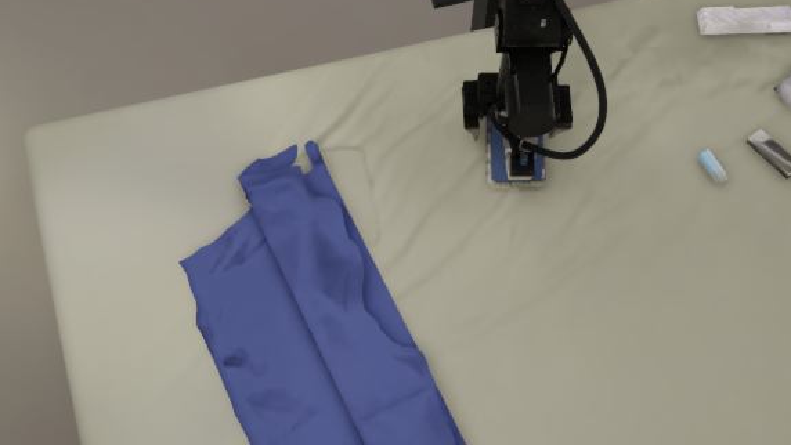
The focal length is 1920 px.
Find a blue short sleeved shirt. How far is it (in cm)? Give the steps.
Position in the image: (357, 368)
Endpoints: (218, 373), (387, 288)
Span in pixels = sqrt((387 - 218)^2 + (373 - 288)^2) = 189 px
Real span: about 23.4 cm
Distance from the camera = focal length * real span / span in pixels = 1920 * 23.4 / 189 = 237.7 cm
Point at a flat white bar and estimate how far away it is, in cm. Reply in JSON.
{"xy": [728, 15], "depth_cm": 258.3}
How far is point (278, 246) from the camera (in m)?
2.404
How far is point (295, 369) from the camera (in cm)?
232.9
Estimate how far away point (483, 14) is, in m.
2.720
